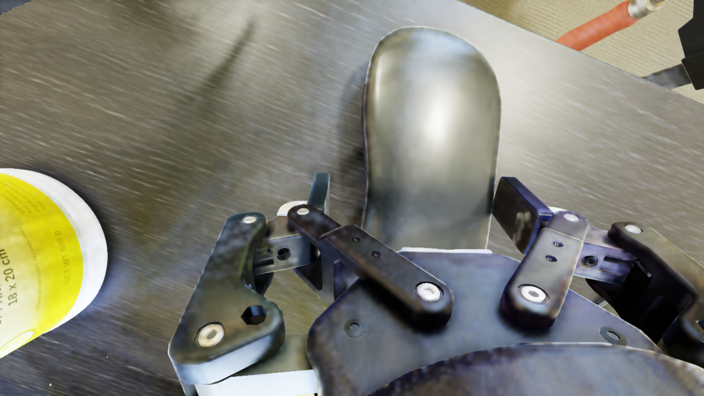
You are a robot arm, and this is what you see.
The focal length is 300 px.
Measured in 3D, the distance from the spot at <181, 357> to the glasses case at pixel <434, 70> is 14.7 centimeters.
The glasses case at pixel <434, 70> lies at roughly 14.7 centimeters from the camera.
The range from the camera to the spot at <64, 7> is 18.6 centimeters.
The camera is separated from the spot at <698, 298> by 7.9 centimeters.
In the depth comparison of the spot at <113, 374> and the spot at <237, 390>, the closer one is the spot at <237, 390>.
Between the spot at <64, 7> and the spot at <237, 390>, the distance is 24.8 centimeters.
